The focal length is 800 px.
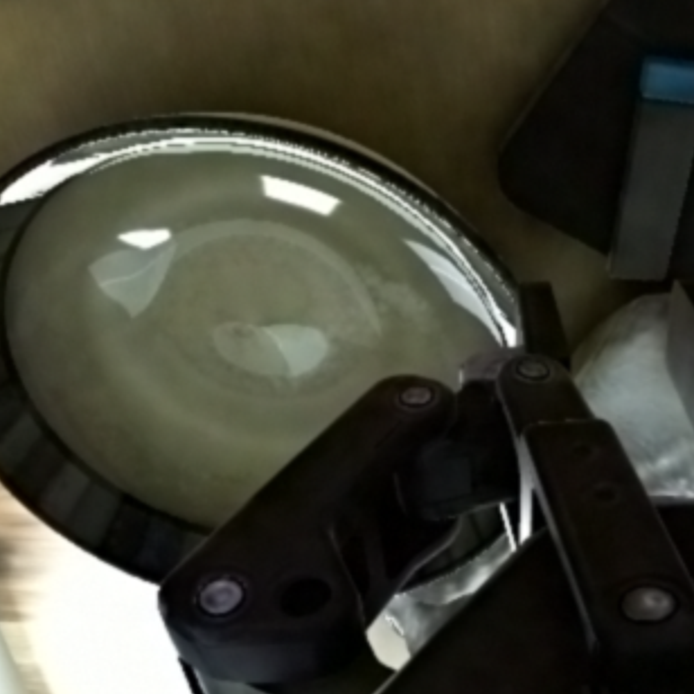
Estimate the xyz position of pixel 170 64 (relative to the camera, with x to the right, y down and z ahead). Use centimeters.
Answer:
(-5.6, -8.5, 22.9)

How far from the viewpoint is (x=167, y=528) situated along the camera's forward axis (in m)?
0.307

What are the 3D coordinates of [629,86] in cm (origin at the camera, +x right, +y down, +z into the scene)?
(7.6, -7.3, 20.3)

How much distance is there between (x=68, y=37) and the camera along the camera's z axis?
226 mm

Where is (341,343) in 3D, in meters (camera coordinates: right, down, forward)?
(-0.002, -0.001, 0.283)

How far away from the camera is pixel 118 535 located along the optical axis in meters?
0.298

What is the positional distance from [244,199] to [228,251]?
0.97 inches

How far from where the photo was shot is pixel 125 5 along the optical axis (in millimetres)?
218

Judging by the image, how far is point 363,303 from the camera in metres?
0.270

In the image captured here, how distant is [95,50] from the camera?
8.97 inches

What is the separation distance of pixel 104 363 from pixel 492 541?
15.4 centimetres

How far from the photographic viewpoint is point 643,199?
217 millimetres

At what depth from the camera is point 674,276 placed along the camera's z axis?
0.787ft

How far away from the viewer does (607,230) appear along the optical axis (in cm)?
23.3
